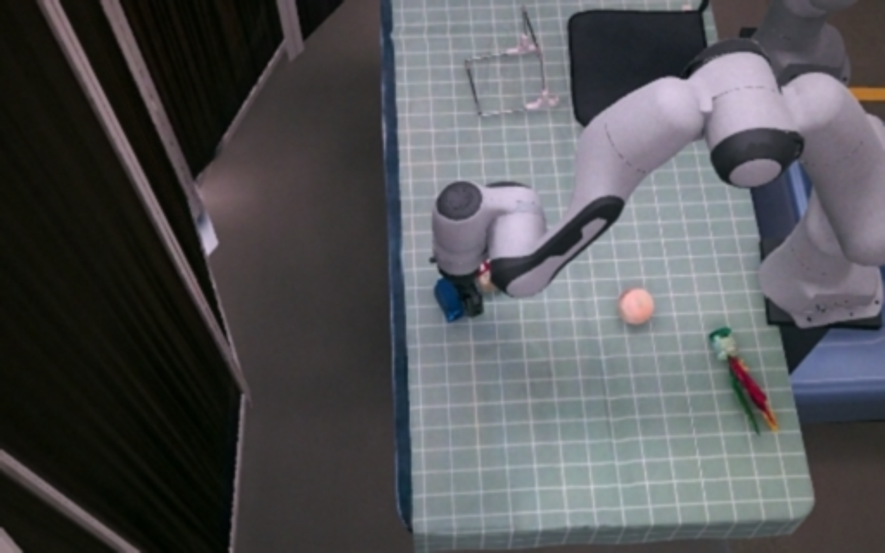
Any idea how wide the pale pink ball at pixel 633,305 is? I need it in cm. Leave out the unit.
6
